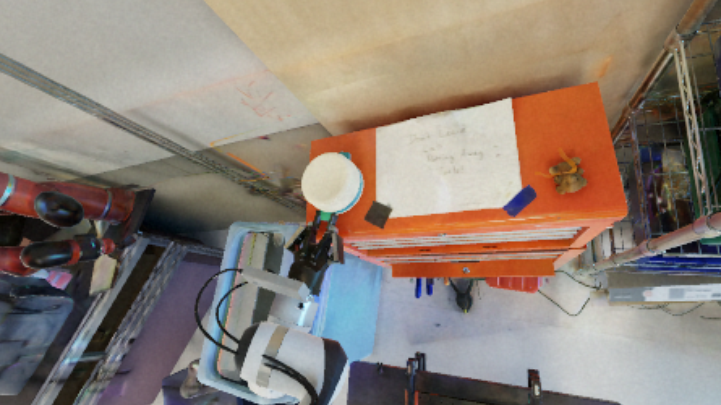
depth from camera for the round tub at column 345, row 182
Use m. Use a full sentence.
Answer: The picture puts the round tub at column 345, row 182 at a depth of 0.646 m.
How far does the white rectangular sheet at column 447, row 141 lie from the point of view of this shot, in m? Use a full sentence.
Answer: The white rectangular sheet at column 447, row 141 has a depth from the camera of 0.674 m.
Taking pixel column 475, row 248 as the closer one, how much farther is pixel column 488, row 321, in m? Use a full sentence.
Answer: In this image, pixel column 488, row 321 is behind pixel column 475, row 248 by roughly 0.521 m.
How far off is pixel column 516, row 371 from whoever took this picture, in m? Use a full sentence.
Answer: The range from the camera to pixel column 516, row 371 is 1.325 m.
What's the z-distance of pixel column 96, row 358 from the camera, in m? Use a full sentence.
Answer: The scene depth at pixel column 96, row 358 is 1.450 m.
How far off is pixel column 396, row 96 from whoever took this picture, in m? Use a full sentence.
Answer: Relative to the camera, pixel column 396, row 96 sits at a depth of 0.760 m.
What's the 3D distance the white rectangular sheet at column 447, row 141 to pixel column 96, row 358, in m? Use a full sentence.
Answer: The real-world distance between the white rectangular sheet at column 447, row 141 and pixel column 96, row 358 is approximately 1.810 m.
